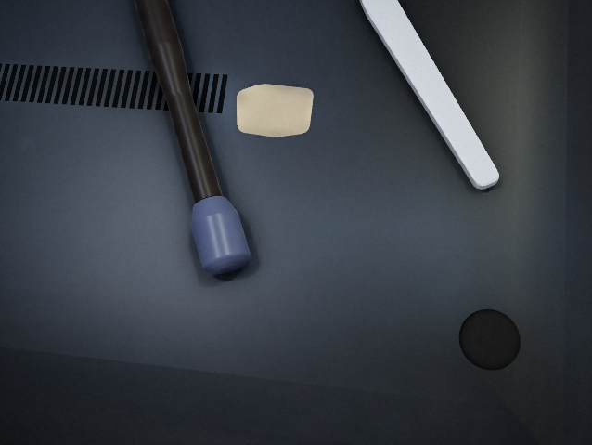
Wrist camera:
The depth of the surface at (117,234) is 17.2cm.
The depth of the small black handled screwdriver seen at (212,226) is 15.9cm.
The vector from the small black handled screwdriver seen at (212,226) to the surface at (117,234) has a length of 3.1cm.
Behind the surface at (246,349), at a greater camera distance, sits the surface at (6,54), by 3.2cm.
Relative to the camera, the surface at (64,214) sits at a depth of 17.6cm.
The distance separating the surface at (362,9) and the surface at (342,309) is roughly 8.6cm.
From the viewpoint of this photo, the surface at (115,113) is 18.2cm away.
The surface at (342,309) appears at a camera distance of 16.0cm.
